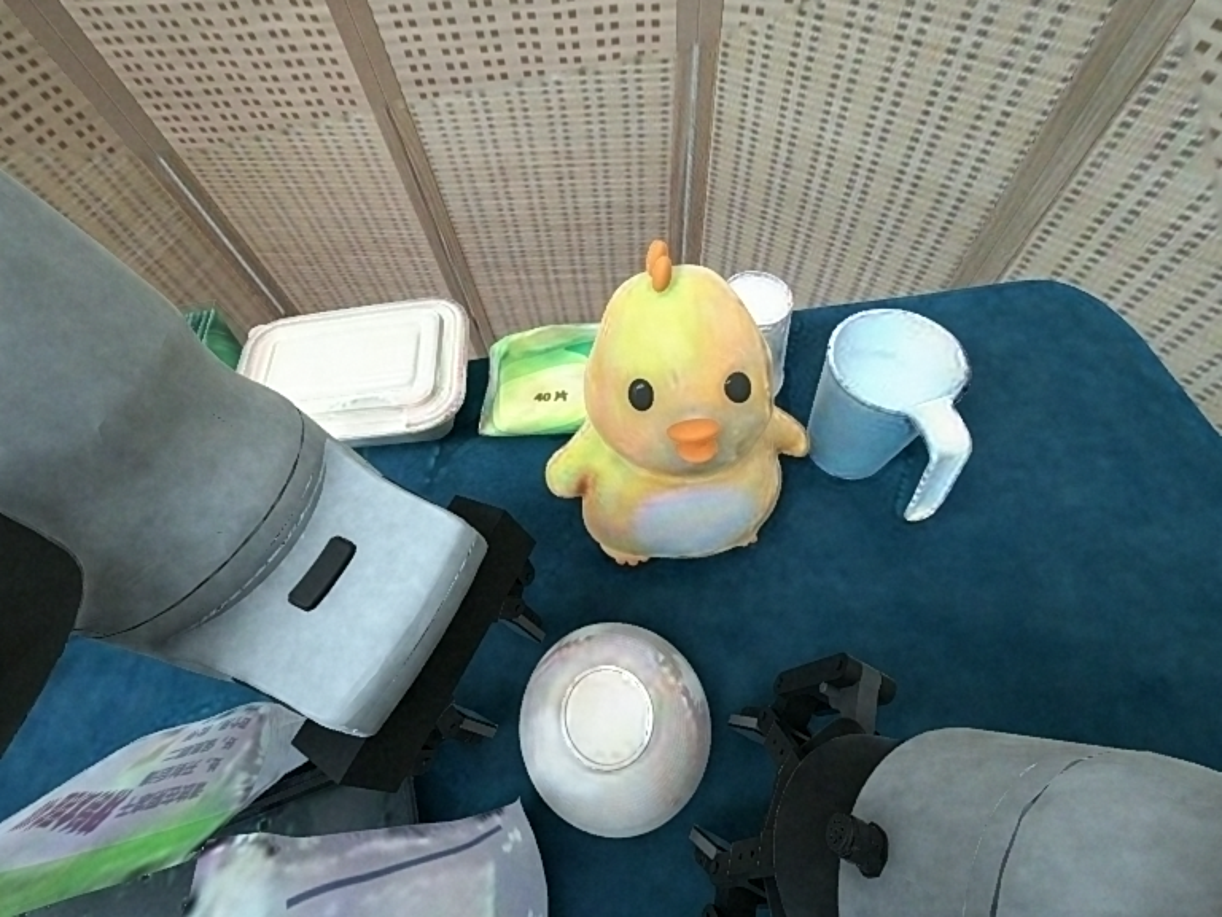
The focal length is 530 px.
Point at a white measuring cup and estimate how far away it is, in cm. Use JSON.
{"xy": [898, 368], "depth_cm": 36.1}
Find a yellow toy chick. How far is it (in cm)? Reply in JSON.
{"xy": [700, 392], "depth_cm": 24.2}
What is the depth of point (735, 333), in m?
0.24
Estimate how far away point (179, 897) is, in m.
0.29
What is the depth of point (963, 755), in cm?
12.8
